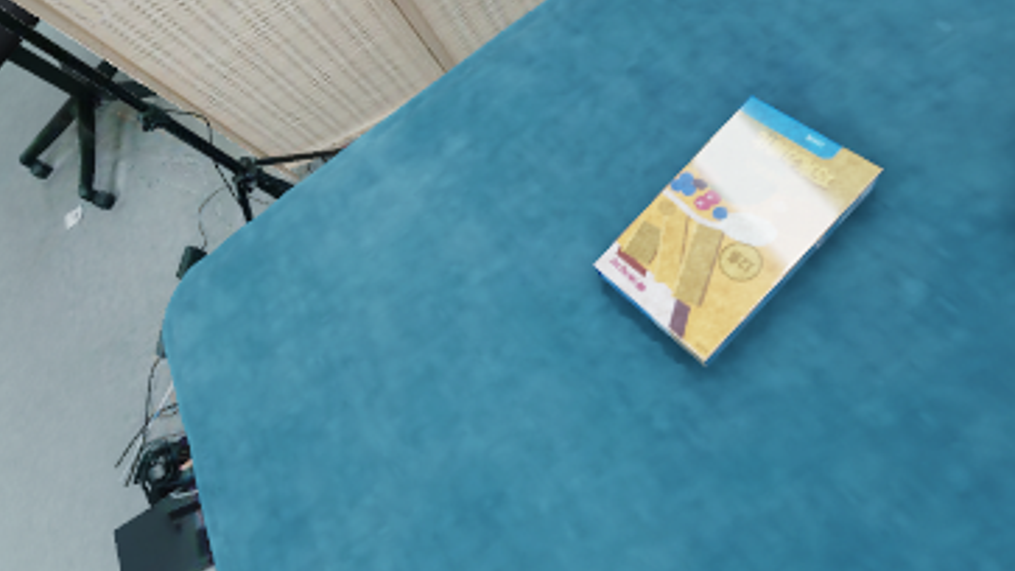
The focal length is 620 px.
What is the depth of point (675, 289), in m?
0.373
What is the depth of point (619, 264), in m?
0.391
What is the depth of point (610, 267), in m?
0.393
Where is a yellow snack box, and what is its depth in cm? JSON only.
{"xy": [728, 239], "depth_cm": 37.2}
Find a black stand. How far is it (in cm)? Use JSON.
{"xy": [255, 174], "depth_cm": 105.6}
